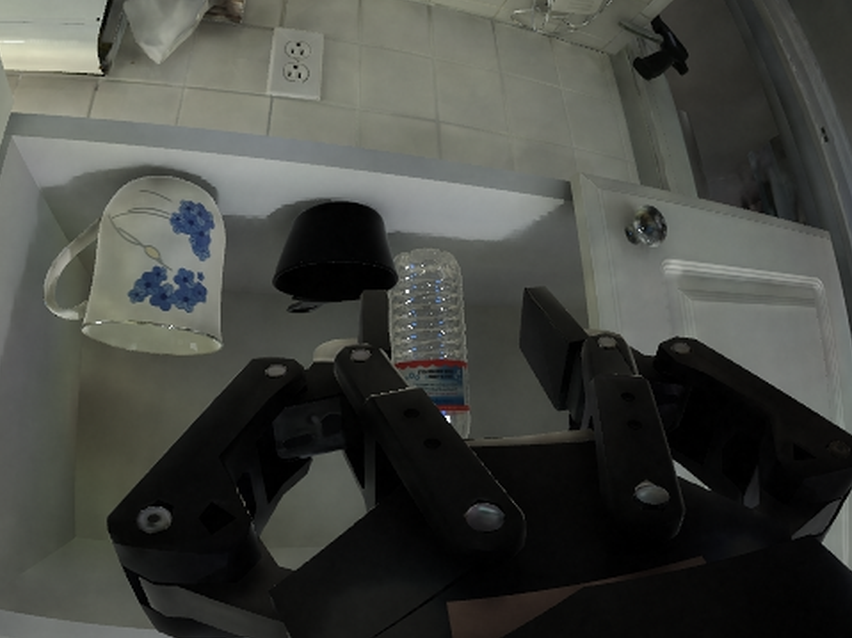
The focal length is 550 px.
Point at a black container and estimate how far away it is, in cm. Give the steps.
Location: (331, 237)
Endpoints: (276, 267), (387, 239)
Apparent size = sqrt((387 - 276)^2 + (267 - 239)^2) = 114 px
Actual size ≈ 7.8 cm
Depth = focal length * actual size / apparent size = 550 * 7.8 / 114 = 37.6 cm
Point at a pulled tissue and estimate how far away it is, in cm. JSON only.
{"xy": [162, 15], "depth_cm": 56.3}
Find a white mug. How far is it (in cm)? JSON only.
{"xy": [141, 274], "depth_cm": 28.5}
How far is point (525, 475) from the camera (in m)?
0.086
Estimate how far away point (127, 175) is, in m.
0.324
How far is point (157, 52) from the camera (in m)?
0.559
